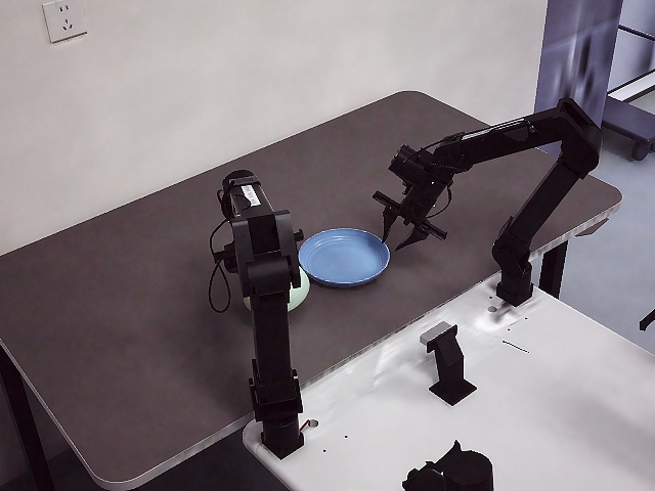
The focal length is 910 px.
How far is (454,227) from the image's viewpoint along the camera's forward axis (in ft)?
6.86

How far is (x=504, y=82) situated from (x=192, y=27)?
48.90 inches

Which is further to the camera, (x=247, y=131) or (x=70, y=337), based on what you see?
(x=247, y=131)

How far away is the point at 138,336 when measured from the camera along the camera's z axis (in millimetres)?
1811

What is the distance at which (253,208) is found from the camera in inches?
54.15

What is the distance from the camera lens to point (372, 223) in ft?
6.93

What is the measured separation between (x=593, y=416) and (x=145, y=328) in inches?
34.37

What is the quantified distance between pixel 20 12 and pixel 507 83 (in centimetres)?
167.2

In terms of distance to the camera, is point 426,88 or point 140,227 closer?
point 140,227

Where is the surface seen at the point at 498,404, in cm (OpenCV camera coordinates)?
(30.7, 28.5, 163.2)

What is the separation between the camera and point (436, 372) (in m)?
1.70

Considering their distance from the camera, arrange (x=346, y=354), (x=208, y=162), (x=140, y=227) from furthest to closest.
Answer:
1. (x=208, y=162)
2. (x=140, y=227)
3. (x=346, y=354)

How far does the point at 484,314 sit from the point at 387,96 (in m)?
0.98

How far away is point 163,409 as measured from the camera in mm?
1648

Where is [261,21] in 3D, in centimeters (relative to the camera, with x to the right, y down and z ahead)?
(-16.1, -54.5, 221.8)

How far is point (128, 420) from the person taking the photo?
1.63 m

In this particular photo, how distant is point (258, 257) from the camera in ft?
4.32
